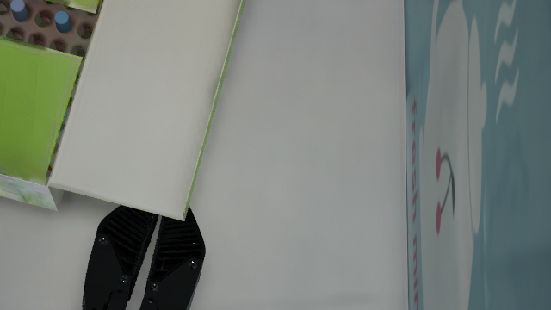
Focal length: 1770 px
Can you tell if the spot at pixel (95, 25) is more than 1500 millimeters away from the camera?
no
how far away is the violet chalk stick seen at (20, 6) from the camera in this shot
Use a full sentence.
The violet chalk stick seen at (20, 6) appears at a camera distance of 966 millimeters.
Range to the blue chalk stick seen at (62, 27)? Use a full sentence.
In this image, the depth of the blue chalk stick seen at (62, 27) is roughly 973 millimeters.
